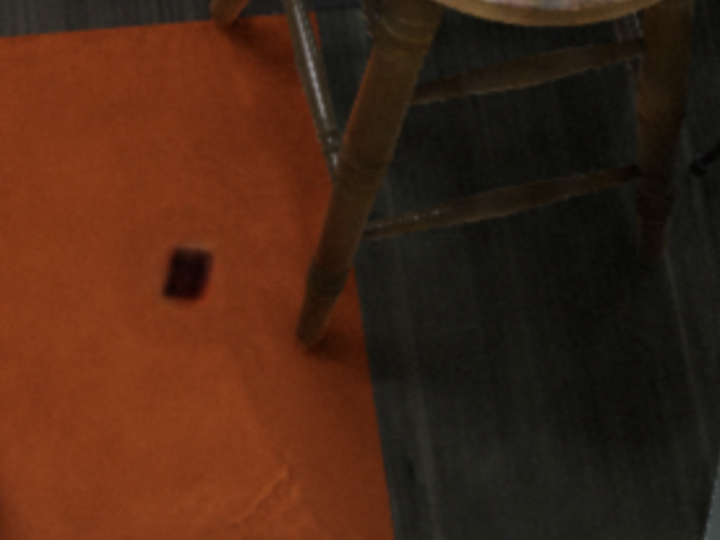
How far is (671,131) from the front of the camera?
1.641m

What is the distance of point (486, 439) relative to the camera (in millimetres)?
1811

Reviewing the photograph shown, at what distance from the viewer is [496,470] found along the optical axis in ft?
5.908

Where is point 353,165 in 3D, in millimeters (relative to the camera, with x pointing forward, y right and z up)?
(1542, -5, 88)

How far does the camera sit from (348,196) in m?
1.581

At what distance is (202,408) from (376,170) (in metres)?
0.370

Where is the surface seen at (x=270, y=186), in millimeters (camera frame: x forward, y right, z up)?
(1884, -92, 86)

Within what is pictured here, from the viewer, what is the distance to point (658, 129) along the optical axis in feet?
5.348

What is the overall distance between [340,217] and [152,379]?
0.306 m

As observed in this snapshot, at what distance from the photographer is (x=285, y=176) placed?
188.9 centimetres

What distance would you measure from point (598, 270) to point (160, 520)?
0.516 m

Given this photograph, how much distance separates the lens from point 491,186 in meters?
1.905

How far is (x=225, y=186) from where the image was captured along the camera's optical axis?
1.879m

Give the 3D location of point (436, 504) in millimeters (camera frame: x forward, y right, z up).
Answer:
(1784, 75, -230)

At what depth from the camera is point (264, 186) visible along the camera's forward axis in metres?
1.883
